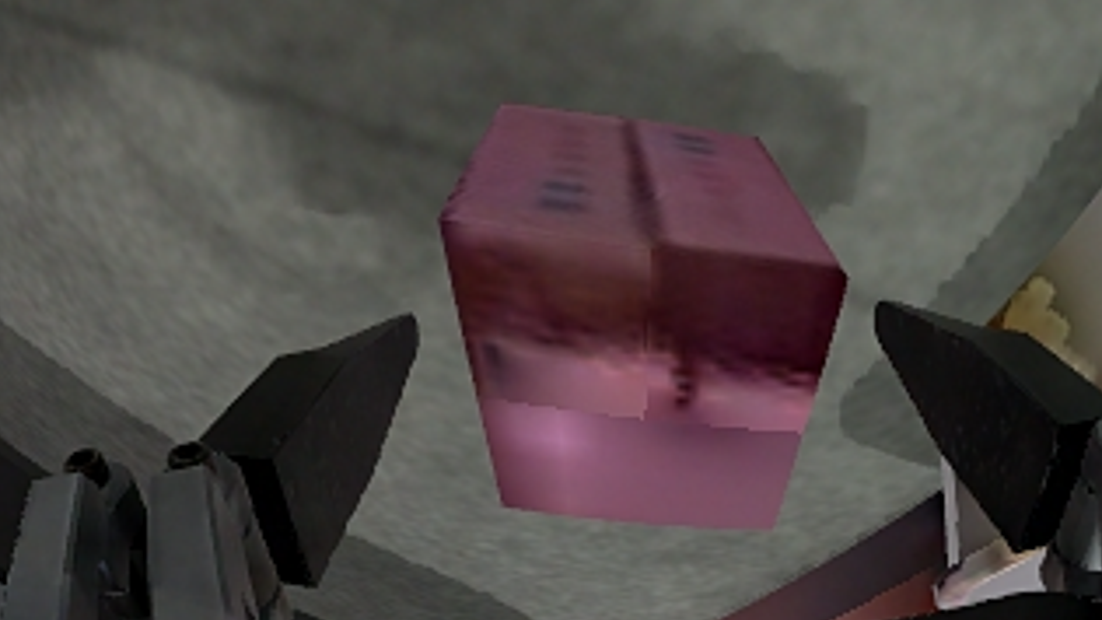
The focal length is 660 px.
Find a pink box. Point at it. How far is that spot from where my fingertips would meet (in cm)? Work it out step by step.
Where the fingertips would meet: pixel (648, 309), depth: about 12.9 cm
Pink box: pixel (676, 250), depth: about 9.4 cm
Forward = object depth - fingertip depth = 9.4 - 12.9 = -3.5 cm
Right of the fingertips: about 0.1 cm
Down from the fingertips: about -1.3 cm
Distance = sqrt(forward^2 + right^2 + down^2) = sqrt((-3.5)^2 + 0.1^2 + (-1.3)^2) = 3.7 cm
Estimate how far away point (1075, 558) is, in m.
0.055
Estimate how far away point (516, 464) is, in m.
0.125
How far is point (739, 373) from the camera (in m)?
0.107
